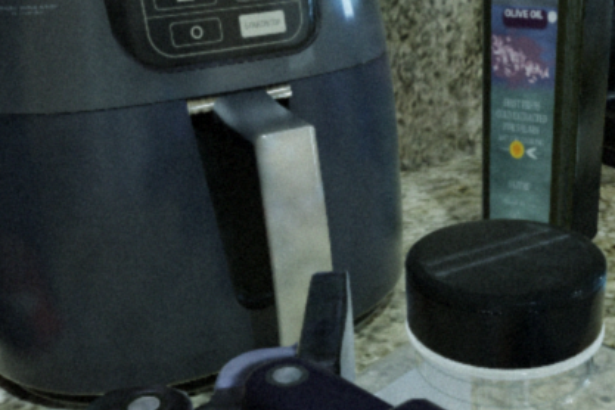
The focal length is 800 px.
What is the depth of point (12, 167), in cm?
37.2
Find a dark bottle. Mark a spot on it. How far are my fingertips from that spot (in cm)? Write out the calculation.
Where the fingertips would meet: at (556, 278), depth: about 16.9 cm
Dark bottle: at (536, 171), depth: about 56.3 cm
Forward = object depth - fingertip depth = 56.3 - 16.9 = 39.4 cm
Right of the fingertips: about 6.1 cm
Down from the fingertips: about -6.3 cm
Straight-line distance = sqrt(forward^2 + right^2 + down^2) = sqrt(39.4^2 + 6.1^2 + (-6.3)^2) = 40.4 cm
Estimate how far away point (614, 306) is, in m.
0.531
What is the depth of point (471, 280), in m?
0.205
